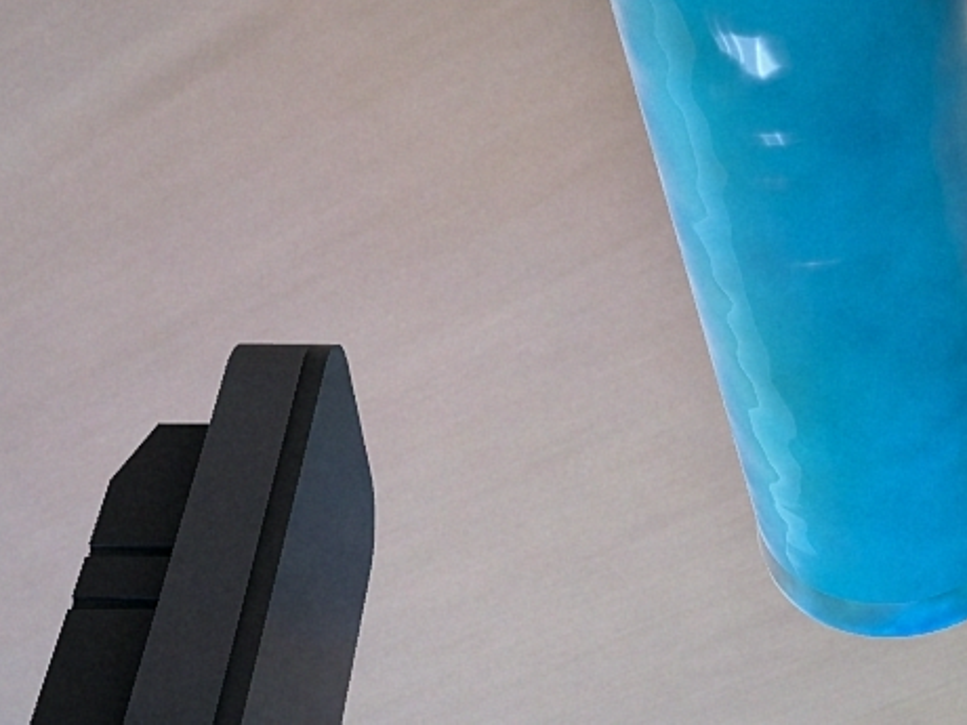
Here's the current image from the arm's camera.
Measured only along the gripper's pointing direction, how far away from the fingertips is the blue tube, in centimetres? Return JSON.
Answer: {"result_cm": 8}
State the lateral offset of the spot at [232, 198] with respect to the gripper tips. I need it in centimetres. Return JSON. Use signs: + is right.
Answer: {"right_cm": -9}
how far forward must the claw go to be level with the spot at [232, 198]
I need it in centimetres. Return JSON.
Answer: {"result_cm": 13}
